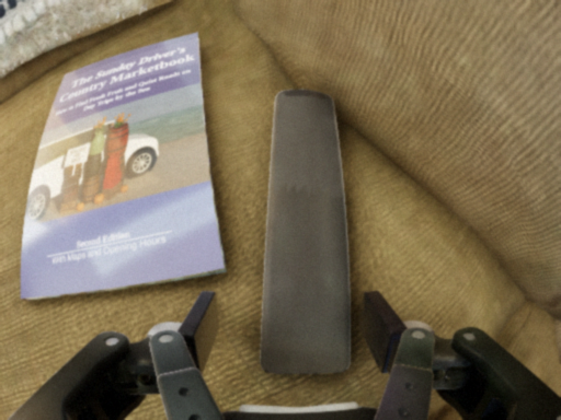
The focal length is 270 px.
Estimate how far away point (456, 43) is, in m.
0.088
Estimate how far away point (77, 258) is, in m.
0.135
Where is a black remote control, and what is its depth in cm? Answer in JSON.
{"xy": [317, 331], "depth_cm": 12.0}
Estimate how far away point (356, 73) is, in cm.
15.7
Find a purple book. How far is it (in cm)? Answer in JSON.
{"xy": [89, 209], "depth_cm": 14.7}
